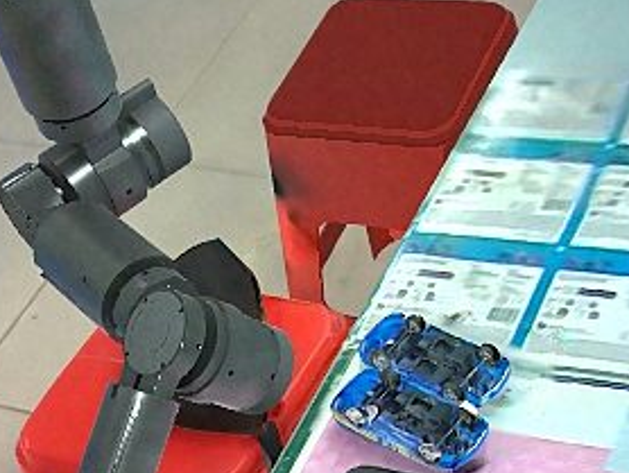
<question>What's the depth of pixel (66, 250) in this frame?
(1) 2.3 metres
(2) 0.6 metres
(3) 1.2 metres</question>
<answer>3</answer>
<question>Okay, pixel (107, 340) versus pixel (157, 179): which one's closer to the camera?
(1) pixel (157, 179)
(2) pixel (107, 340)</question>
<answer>1</answer>
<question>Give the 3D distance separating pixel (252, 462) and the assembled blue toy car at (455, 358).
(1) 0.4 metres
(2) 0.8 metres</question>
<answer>1</answer>
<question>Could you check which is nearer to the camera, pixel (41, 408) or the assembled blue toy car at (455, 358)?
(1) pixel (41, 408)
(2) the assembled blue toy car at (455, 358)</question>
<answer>2</answer>
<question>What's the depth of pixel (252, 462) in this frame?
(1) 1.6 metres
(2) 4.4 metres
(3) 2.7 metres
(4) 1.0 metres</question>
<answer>1</answer>
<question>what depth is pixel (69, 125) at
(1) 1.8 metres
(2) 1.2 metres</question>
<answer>2</answer>
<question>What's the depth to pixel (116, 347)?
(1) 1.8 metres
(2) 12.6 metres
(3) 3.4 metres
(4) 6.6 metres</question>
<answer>1</answer>
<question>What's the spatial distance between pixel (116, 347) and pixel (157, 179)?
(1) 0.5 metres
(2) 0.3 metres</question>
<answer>1</answer>
